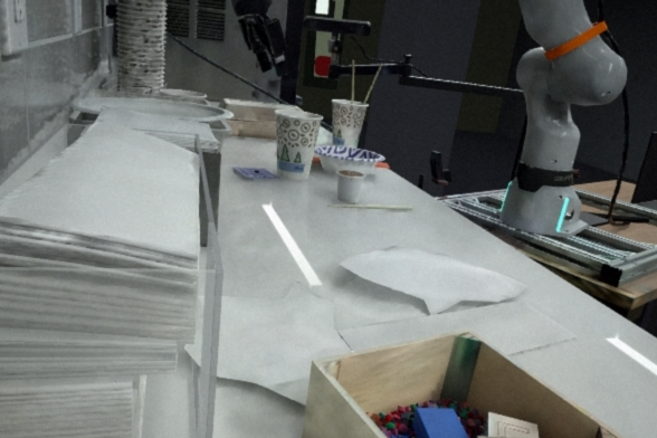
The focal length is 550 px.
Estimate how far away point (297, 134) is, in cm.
97.3
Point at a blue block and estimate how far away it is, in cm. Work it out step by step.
Position in the image: (440, 435)
Endpoints: (416, 436), (467, 436)
Size in pixels = 467 - 416 = 51 px
Physical size ≈ 3.2 cm
Distance from the camera = focal length · physical size / size in pixels = 550 · 3.2 / 51 = 34.5 cm
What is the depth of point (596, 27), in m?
1.05
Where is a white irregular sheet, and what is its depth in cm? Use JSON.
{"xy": [468, 283], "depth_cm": 60.9}
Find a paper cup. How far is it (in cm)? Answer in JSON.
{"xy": [291, 150], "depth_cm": 98.5}
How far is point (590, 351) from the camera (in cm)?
53.1
